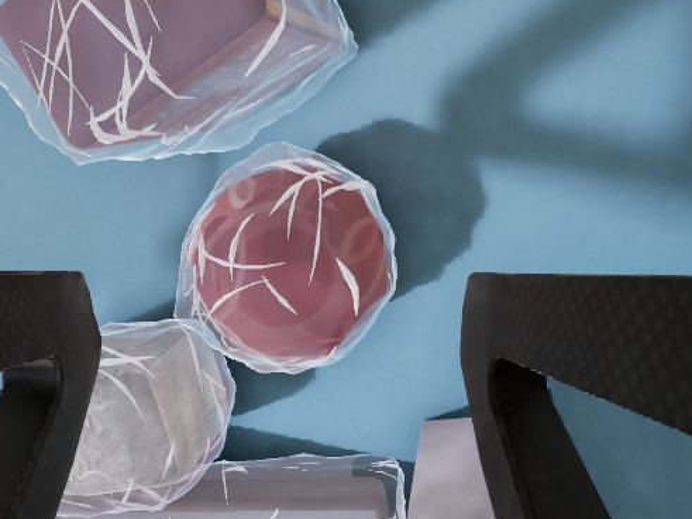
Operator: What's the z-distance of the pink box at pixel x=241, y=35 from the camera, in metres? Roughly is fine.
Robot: 0.08 metres.
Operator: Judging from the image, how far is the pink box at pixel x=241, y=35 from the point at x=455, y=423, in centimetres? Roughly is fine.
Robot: 10 centimetres.
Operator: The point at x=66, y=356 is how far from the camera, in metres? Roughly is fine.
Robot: 0.08 metres.
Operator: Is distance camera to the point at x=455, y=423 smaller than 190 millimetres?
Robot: Yes.
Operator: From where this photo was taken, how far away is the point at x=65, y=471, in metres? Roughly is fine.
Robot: 0.08 metres.
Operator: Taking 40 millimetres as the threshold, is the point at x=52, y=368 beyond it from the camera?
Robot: Yes.
